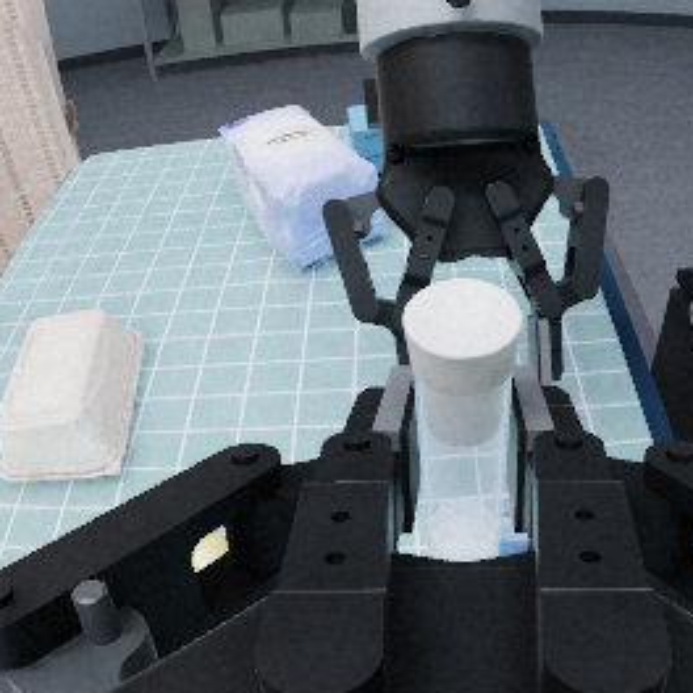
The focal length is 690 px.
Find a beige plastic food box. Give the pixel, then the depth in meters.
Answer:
(77,360), 0.575 meters

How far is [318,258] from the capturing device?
70.7 cm

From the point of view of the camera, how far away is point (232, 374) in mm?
618

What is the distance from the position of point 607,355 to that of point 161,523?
21.49 inches

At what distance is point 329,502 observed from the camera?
0.293ft

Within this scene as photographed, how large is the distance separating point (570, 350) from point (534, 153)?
0.319m

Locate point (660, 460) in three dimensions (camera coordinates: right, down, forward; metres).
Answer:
(0.050, 0.019, 0.101)

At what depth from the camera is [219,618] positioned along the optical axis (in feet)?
0.340

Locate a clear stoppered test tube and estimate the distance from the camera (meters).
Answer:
(463,513), 0.145 meters

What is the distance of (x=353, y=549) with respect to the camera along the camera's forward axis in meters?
0.079

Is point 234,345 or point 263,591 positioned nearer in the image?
point 263,591

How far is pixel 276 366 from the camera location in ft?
2.032

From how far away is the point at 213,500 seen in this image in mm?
101

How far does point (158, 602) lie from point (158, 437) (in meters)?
0.501

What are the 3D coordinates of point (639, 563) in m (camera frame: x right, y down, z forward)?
(0.032, 0.025, 0.070)

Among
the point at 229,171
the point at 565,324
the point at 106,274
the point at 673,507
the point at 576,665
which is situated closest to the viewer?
the point at 576,665

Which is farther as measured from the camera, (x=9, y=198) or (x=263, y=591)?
(x=9, y=198)

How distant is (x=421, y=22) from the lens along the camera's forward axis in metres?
0.267

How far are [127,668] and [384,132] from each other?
0.881 ft
